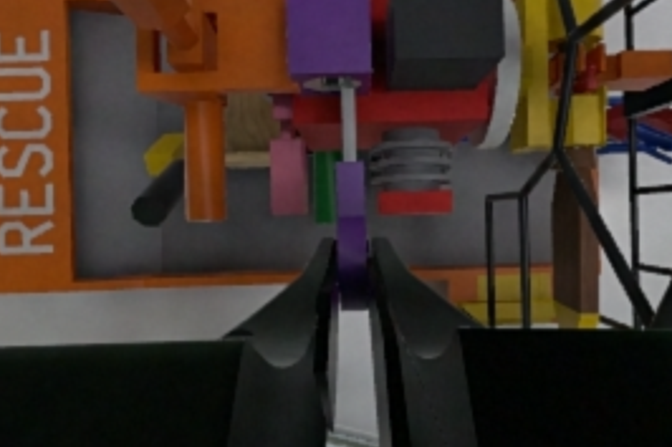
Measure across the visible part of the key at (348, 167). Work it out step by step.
Real size ≈ 6.7 cm
Opposite edges: (346, 76), (353, 310)
Size in the image = sqrt((353 - 346)^2 + (310 - 76)^2) = 234 px
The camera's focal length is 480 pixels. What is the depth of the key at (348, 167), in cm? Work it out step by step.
Distance from the camera = focal length * real size / size in the image = 480 * 6.7 / 234 = 13.7 cm
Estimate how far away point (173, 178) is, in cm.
23.0
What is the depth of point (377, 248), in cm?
13.0
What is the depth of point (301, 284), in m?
0.104
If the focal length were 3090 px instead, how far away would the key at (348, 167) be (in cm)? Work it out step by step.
Distance from the camera = focal length * real size / size in the image = 3090 * 6.7 / 234 = 88.5 cm
